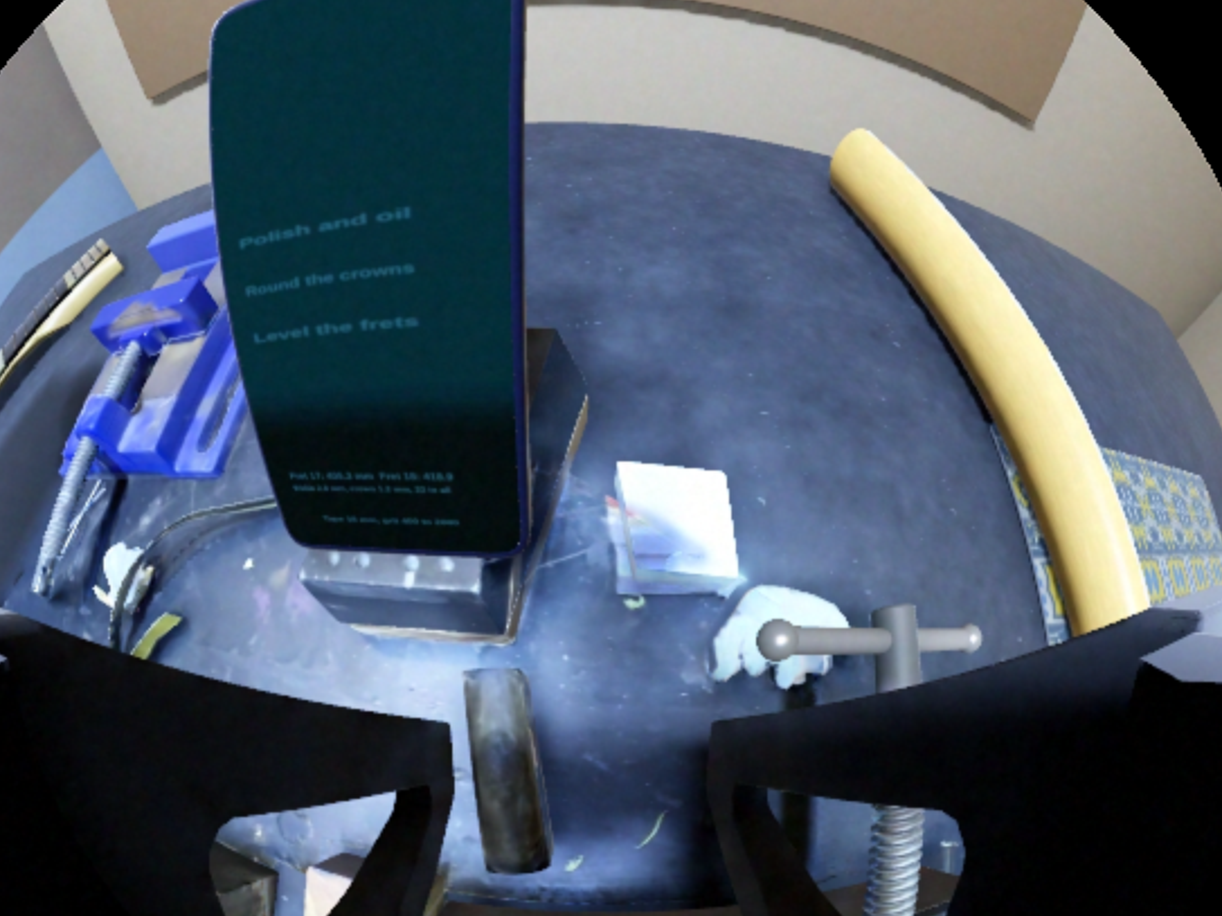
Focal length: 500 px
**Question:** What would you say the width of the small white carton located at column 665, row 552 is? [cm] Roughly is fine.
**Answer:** 4 centimetres.

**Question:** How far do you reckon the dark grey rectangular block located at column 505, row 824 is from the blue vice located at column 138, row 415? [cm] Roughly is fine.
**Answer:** 27 centimetres.

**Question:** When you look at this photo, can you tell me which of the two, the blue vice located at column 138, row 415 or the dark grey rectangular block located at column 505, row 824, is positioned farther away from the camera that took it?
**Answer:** The blue vice.

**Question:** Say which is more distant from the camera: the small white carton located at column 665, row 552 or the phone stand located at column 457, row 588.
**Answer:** The small white carton.

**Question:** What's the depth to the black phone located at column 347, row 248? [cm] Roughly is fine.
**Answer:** 9 centimetres.

